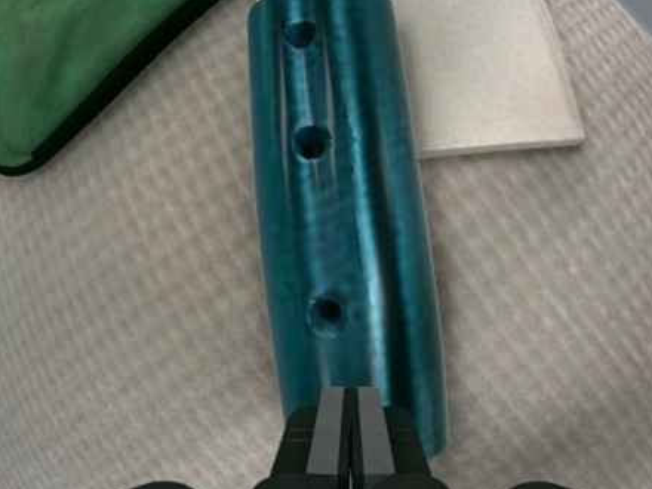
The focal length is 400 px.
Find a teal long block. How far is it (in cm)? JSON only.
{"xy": [326, 280], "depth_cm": 12.0}
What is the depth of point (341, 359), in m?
0.117
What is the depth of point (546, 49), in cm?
15.8
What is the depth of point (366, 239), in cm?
11.9
